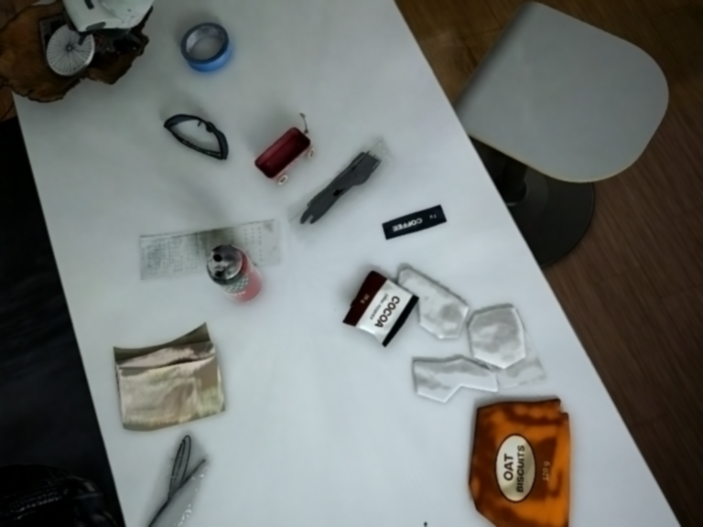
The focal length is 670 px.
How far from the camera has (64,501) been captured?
3.527 feet

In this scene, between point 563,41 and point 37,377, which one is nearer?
point 37,377

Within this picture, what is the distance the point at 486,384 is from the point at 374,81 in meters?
0.59

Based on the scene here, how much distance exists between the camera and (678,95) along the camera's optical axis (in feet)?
6.47

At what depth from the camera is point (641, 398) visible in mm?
1709

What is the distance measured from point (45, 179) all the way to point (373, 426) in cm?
75.8

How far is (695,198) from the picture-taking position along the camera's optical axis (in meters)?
1.86

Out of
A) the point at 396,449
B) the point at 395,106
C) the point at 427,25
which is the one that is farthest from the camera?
the point at 427,25

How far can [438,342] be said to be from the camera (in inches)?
42.07

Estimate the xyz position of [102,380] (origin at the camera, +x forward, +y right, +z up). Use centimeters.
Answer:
(110.7, -41.3, -19.3)

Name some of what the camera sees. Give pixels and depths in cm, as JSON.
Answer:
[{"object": "long receipt", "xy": [265, 244], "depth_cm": 115.3}, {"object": "beige wrapper", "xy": [144, 388], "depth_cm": 108.4}, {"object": "flat whitish slab", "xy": [495, 344], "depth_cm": 104.9}, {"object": "orange brown package", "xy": [522, 489], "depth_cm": 97.0}]

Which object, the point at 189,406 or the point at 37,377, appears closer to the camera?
the point at 189,406

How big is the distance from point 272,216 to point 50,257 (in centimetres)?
57.0

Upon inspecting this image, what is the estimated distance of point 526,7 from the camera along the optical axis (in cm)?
147.9

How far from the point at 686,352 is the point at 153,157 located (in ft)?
4.59

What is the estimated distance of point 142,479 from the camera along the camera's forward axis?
1.05 meters

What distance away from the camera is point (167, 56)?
4.283 ft

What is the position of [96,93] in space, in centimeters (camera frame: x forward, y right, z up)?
(129.4, -49.4, 32.9)
